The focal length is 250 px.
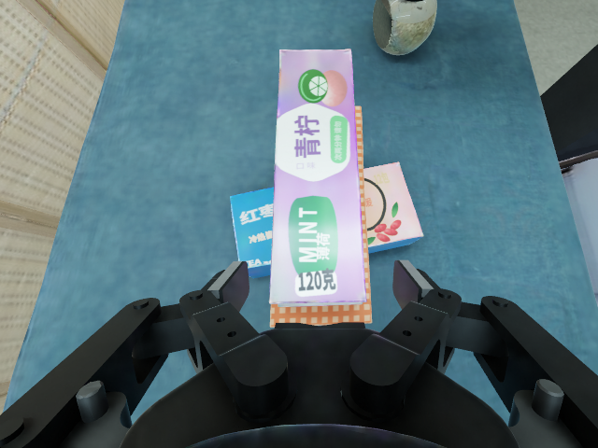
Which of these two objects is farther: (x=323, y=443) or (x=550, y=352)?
(x=550, y=352)

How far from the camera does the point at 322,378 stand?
0.064m

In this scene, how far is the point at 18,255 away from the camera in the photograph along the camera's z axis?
2.570 ft

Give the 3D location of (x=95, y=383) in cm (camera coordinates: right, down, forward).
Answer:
(-4.9, 3.9, 6.7)

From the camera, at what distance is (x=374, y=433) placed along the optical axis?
0.026 metres

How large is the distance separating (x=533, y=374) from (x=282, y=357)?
0.068 meters

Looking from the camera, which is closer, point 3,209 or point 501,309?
point 501,309

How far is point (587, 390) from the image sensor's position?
0.172 feet

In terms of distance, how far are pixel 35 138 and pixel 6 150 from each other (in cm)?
6.6

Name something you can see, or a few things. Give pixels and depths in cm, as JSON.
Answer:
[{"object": "purple toothpaste box", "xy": [325, 100], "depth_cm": 17.6}, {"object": "clear jar", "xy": [393, 35], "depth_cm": 36.1}]

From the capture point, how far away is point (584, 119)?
15.77 inches

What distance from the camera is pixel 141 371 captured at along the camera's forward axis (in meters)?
0.096

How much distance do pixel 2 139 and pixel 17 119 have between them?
0.059 metres

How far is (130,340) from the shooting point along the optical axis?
0.280ft

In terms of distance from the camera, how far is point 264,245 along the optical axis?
286mm

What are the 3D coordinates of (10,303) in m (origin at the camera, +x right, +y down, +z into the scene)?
(-0.793, 0.222, 0.788)

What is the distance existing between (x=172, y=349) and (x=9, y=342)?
42.23 inches

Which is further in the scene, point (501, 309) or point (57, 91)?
point (57, 91)
